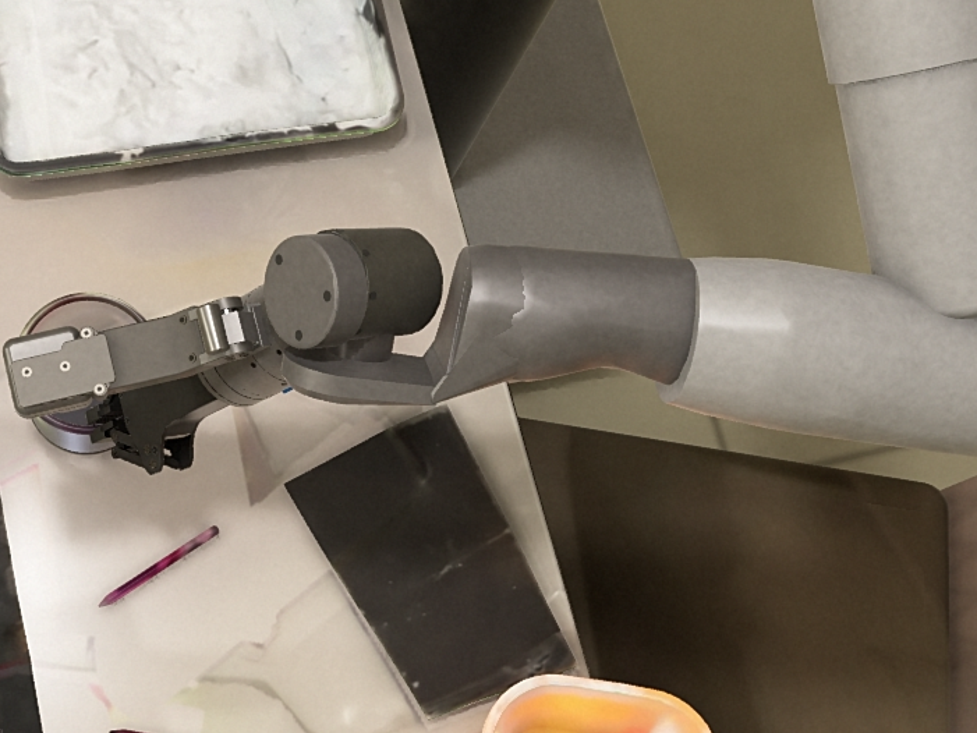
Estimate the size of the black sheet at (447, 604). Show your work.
Real span ≈ 19.1 cm
Edge pixels: (363, 441), (494, 695)
Span in pixels = √((494 − 363)² + (695 − 441)²) = 286 px
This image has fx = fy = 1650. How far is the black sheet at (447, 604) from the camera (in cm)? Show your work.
Distance = focal length × real span ÷ span in pixels = 1650 × 19.1 ÷ 286 = 110.2 cm
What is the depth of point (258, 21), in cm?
121.4
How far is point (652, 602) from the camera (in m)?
1.476
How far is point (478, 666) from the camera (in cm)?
110.4
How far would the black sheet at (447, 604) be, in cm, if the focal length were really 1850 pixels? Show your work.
Distance = focal length × real span ÷ span in pixels = 1850 × 19.1 ÷ 286 = 123.5 cm
